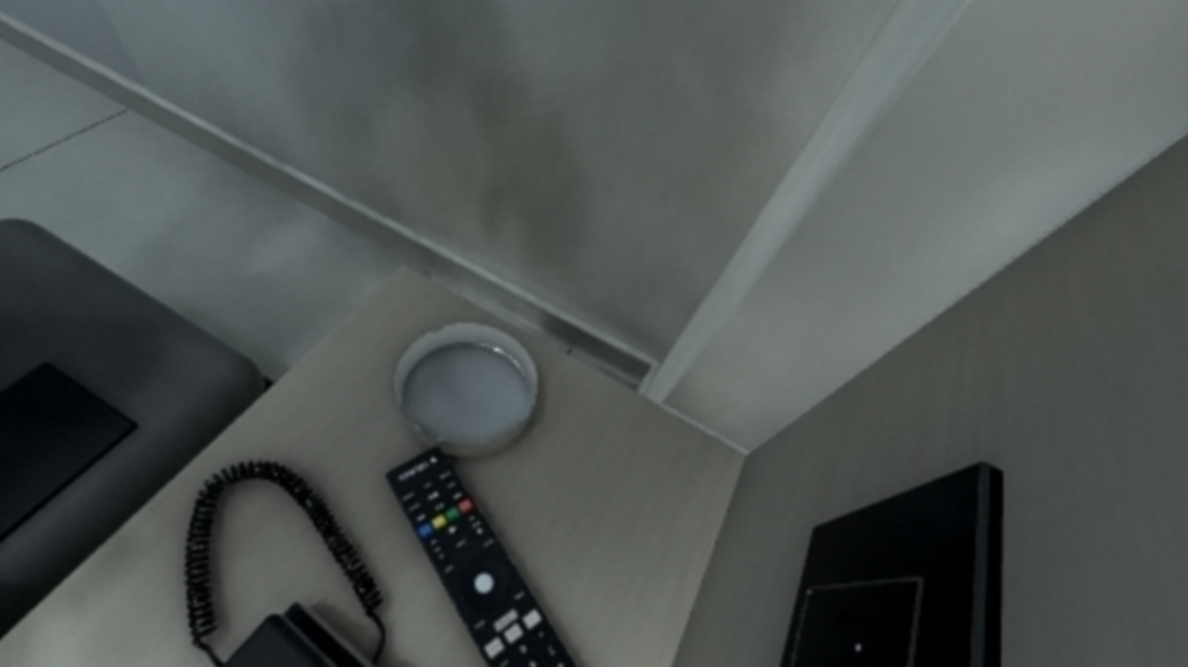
* **true width of the ashtray:** 12.1 cm.
* **the ashtray observed depth:** 40.4 cm.
